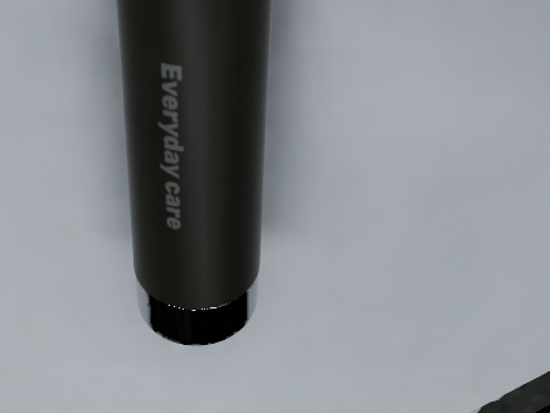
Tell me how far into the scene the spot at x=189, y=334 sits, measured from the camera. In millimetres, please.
Around 150 millimeters.
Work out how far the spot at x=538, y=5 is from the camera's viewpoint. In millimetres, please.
134 millimeters, roughly.
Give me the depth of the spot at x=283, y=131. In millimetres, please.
I'd estimate 151 millimeters.
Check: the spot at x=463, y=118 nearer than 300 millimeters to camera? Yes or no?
Yes.
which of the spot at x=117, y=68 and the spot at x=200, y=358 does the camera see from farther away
My answer is the spot at x=200, y=358.
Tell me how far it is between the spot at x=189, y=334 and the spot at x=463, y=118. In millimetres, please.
That's roughly 50 millimeters.
